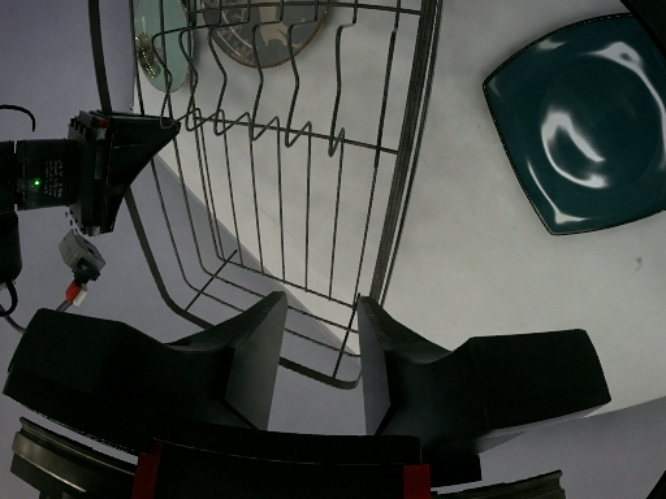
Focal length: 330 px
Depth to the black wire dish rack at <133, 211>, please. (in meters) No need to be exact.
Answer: 0.28 meters.
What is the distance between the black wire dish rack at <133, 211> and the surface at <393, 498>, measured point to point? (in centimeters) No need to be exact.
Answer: 33 centimeters.
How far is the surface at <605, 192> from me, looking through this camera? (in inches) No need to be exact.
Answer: 9 inches.
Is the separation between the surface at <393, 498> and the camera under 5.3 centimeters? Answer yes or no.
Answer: Yes.
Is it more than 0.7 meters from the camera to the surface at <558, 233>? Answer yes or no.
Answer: No.
